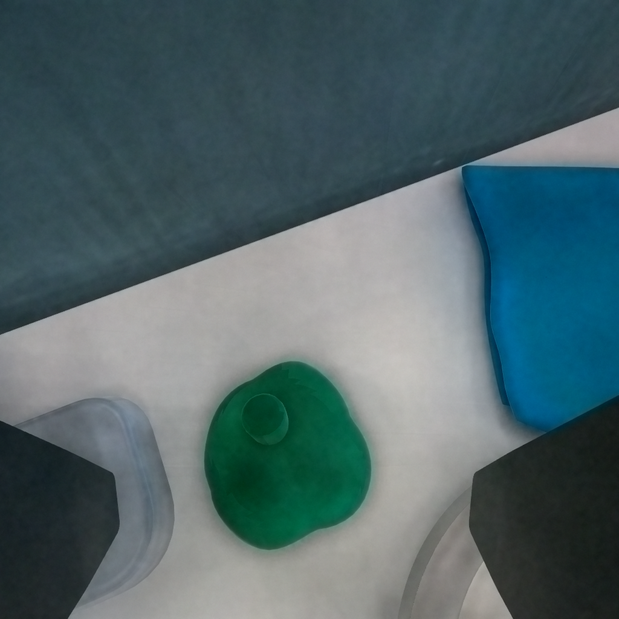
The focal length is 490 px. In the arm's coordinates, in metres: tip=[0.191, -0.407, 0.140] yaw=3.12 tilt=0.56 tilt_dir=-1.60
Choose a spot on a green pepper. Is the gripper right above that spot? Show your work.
Green pepper: at (296, 485)
Where the gripper would land: (298, 488)
Error right in the image ≈ -0.001 m
Error up in the image ≈ 0.000 m
Image right, in the arm's axes = (cos(yaw), sin(yaw)) = (cos(3.12), sin(3.12)) = (-1.000, 0.022)
Image up, in the arm's axes = (-sin(yaw), cos(yaw)) = (-0.022, -1.000)
Move = error right * image right + error up * image up = -0.001 * (-1.000, 0.022) + 0.000 * (-0.022, -1.000) = (0.001, 0.000) m
Target = tip + move = (0.191, -0.407) + (0.001, 0.000) = (0.192, -0.407) m
Distance to move = sqrt(0.001^2 + 0.000^2) = 0.001 m
Lined up (within 0.02 m)? 0.001 < 0.02, so yes
